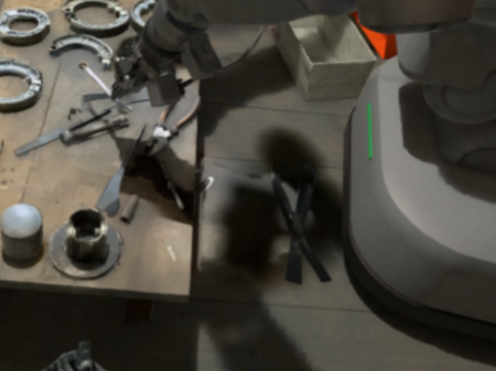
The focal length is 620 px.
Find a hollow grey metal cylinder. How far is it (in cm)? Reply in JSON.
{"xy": [84, 235], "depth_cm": 91.9}
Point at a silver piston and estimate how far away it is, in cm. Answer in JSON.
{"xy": [21, 242], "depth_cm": 85.8}
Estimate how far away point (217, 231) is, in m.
1.261
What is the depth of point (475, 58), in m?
0.957
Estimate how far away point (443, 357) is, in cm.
112.1
